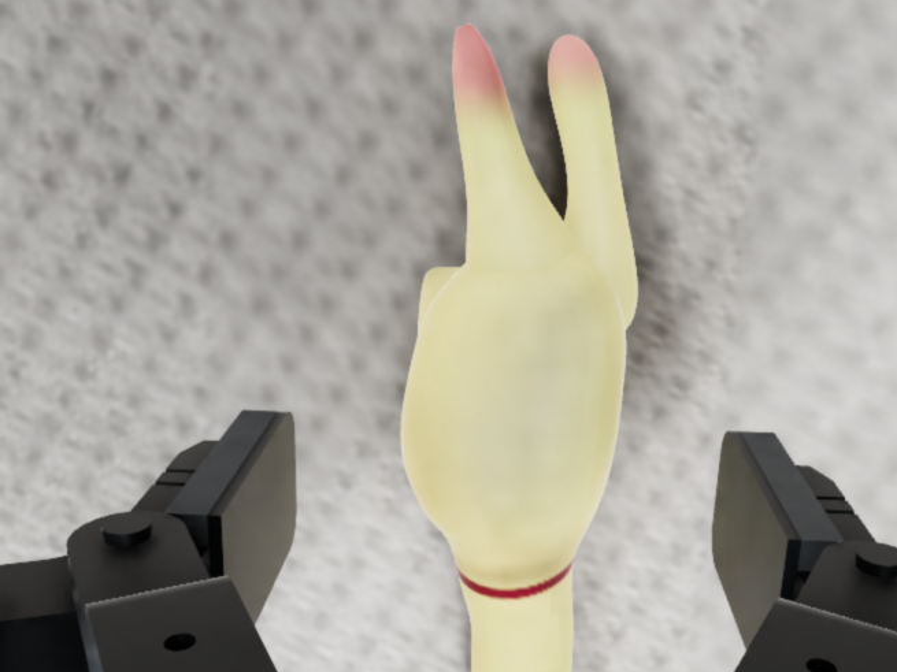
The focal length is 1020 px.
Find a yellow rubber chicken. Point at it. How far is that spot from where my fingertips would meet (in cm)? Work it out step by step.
Where the fingertips would meet: pixel (506, 482), depth ≈ 15.5 cm
Yellow rubber chicken: pixel (506, 453), depth ≈ 17.2 cm
Forward = object depth - fingertip depth = 17.2 - 15.5 = 1.7 cm
Right of the fingertips ≈ 0.0 cm
Down from the fingertips ≈ -0.3 cm
Distance = sqrt(forward^2 + right^2 + down^2) = sqrt(1.7^2 + 0.0^2 + (-0.3)^2) = 1.7 cm
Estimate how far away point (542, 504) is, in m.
0.178
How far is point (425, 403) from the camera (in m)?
0.176
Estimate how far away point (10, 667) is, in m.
0.103
